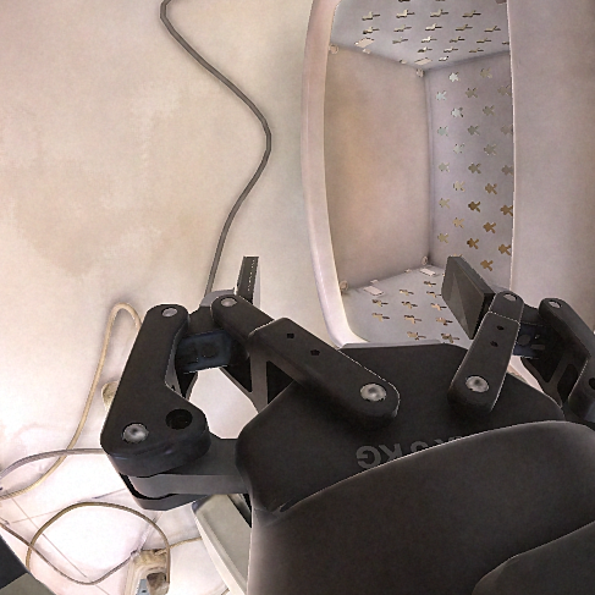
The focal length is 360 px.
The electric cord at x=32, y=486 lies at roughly 27.4 centimeters from the camera.
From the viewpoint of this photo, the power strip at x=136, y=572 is 36.1 centimeters away.
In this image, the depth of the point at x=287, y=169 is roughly 36.2 centimeters.
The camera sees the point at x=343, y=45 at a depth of 33.6 centimeters.
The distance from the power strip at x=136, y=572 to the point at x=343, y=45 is 72.1 centimeters.
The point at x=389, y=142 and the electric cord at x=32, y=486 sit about 58.2 centimeters from each other.
